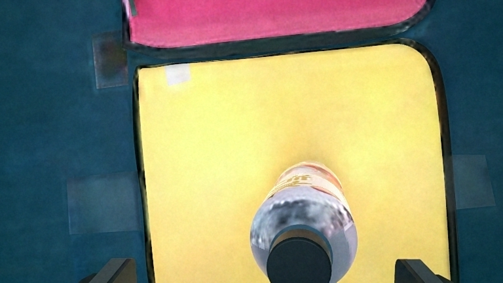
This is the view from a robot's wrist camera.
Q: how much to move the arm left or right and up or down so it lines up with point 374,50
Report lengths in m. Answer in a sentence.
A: The move is 0.106 meters to the right and 0.106 meters up.
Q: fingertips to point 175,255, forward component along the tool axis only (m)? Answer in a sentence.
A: I'd say 0.260 meters.
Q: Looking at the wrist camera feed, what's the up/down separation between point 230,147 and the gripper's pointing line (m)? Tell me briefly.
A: Approximately 0.013 meters up.
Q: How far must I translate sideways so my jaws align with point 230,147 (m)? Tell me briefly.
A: Something like 0.031 meters to the left.
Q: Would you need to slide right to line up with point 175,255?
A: No
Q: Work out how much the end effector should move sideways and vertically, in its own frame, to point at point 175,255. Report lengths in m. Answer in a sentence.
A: The sideways and vertical offset from the gripper's axis to point 175,255 is 0.085 meters to the left and 0.093 meters down.
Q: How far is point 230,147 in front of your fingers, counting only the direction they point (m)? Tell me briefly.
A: Estimated 0.266 meters.
